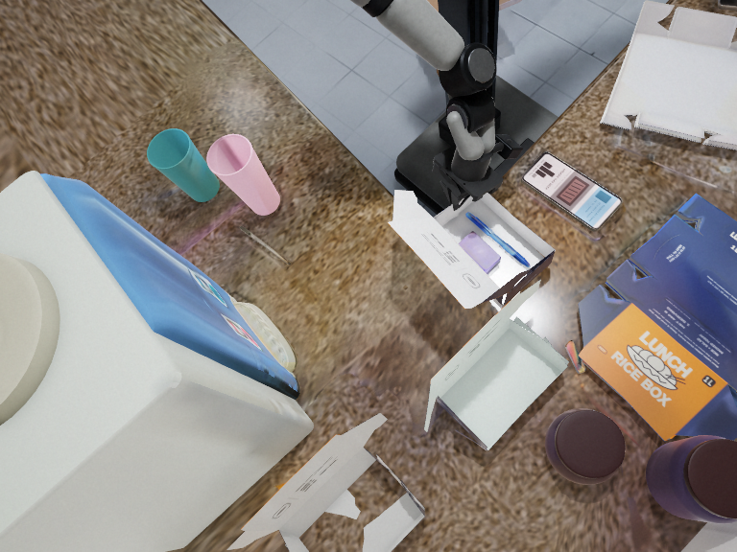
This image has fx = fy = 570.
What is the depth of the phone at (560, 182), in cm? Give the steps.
True span ≈ 16.6 cm
Edges: (532, 164), (610, 216)
Span in pixels = sqrt((610 - 532)^2 + (216 - 164)^2) = 94 px
Depth = focal length * true span / span in pixels = 570 * 16.6 / 94 = 100.7 cm
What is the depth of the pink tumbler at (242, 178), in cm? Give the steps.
True span ≈ 7.2 cm
Edges: (232, 189), (260, 160)
Span in pixels = sqrt((260 - 232)^2 + (189 - 160)^2) = 40 px
Depth = focal length * true span / span in pixels = 570 * 7.2 / 40 = 102.6 cm
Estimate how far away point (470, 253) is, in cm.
97.3
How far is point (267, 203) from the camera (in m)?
1.09
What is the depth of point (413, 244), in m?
0.85
